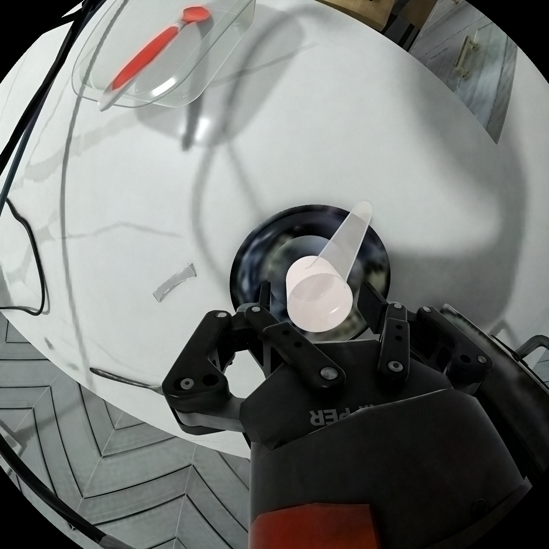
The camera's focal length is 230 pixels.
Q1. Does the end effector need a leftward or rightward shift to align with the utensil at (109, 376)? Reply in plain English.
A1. In this image, the utensil at (109, 376) sits on the gripper's left.

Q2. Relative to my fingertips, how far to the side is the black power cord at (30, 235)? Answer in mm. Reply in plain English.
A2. Measured left/right from the fingertips, the black power cord at (30, 235) sits 355 millimetres left.

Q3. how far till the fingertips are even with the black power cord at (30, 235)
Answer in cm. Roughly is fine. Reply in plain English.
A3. The black power cord at (30, 235) lies ahead of the gripper tips, along the gripper axis, by 3 centimetres.

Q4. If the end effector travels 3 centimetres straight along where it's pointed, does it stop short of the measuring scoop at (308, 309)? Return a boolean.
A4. false

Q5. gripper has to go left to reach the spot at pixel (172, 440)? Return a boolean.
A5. true

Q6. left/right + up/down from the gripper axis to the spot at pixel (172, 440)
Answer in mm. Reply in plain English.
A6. To line the gripper up with the spot at pixel (172, 440) in its own frame, it should move 216 millimetres left and 323 millimetres down.

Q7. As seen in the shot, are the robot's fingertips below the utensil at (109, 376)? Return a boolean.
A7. False.

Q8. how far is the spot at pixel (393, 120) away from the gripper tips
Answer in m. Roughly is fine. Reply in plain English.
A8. Straight-line range from the fingertips to the spot at pixel (393, 120): 0.17 metres.

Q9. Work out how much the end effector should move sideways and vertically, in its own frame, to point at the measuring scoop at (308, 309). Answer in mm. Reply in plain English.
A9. In the tool frame, pointing the fingers straight at the measuring scoop at (308, 309) calls for a shift of 1 millimetre left and 27 millimetres down.

